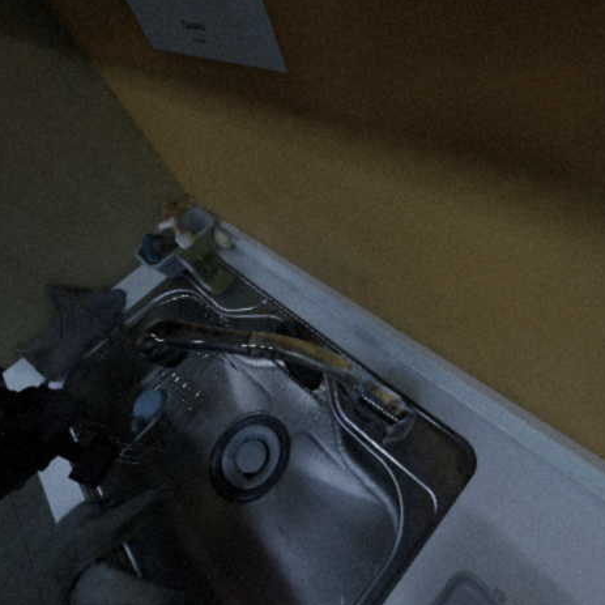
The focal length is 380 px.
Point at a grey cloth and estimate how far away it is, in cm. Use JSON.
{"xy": [76, 331], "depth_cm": 91.0}
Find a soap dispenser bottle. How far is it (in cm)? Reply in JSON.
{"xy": [188, 243], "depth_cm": 78.3}
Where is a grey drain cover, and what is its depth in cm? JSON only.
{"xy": [259, 457], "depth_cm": 85.6}
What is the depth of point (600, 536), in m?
0.470
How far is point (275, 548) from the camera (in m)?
0.731
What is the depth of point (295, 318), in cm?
79.2
